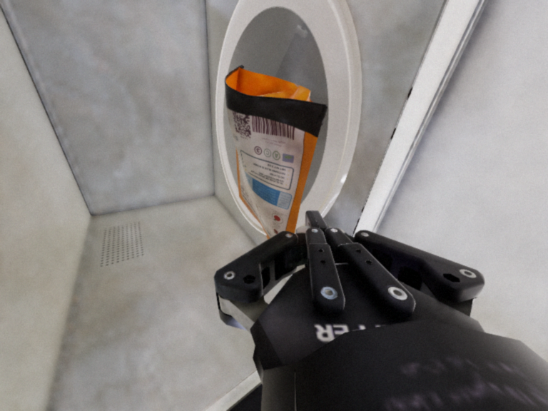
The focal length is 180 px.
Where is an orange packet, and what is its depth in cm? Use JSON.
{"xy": [285, 149], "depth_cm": 15.0}
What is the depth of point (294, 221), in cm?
18.4
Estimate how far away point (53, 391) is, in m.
0.139
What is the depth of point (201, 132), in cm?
36.2
